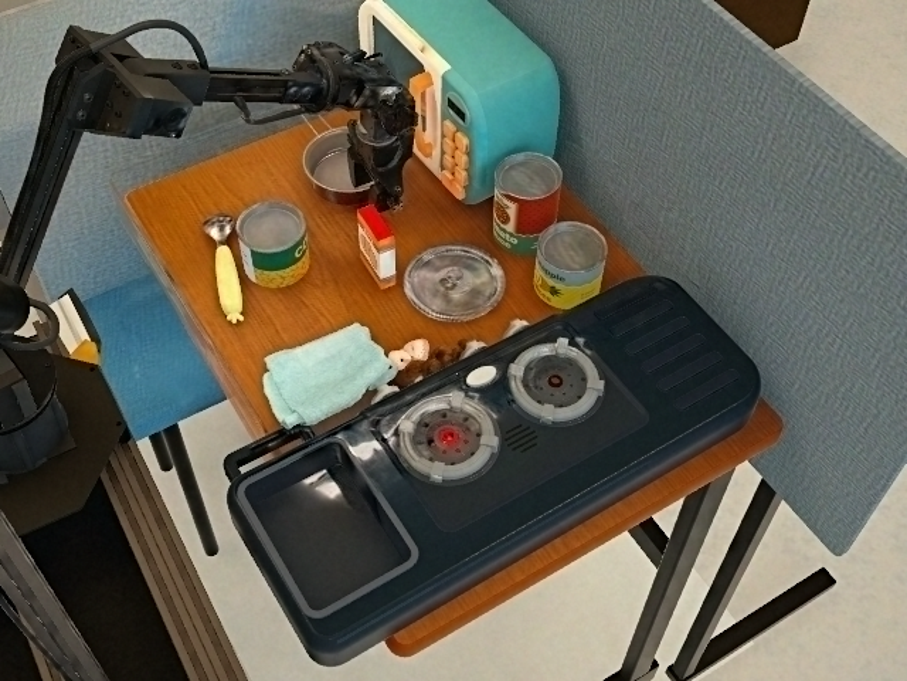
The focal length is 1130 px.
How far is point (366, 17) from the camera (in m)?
1.179
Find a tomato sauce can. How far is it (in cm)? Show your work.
Pixel: (520, 179)
Edges: (525, 255), (529, 151)
Size in the image = sqrt((529 - 525)**2 + (255 - 151)**2) = 104 px
Real size ~ 10.3 cm
Depth = focal length * real size / size in the image = 1130 * 10.3 / 104 = 111.9 cm
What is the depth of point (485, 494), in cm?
94.0
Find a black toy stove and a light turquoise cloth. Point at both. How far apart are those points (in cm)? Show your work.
Black toy stove: at (393, 507), depth ~ 92.9 cm
Light turquoise cloth: at (301, 376), depth ~ 104.6 cm
Offset across the image ~ 13.8 cm
Depth offset = 104.6 - 92.9 = 11.7 cm
Total distance = sqrt(offset across the image**2 + depth offset**2) = sqrt(13.8**2 + 11.7**2) = 18.1 cm
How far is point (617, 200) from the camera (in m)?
1.148
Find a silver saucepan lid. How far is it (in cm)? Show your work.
Pixel: (476, 284)
Edges: (404, 282), (505, 282)
Size in the image = 505 - 404 = 101 px
Real size ~ 10.1 cm
Depth = focal length * real size / size in the image = 1130 * 10.1 / 101 = 113.0 cm
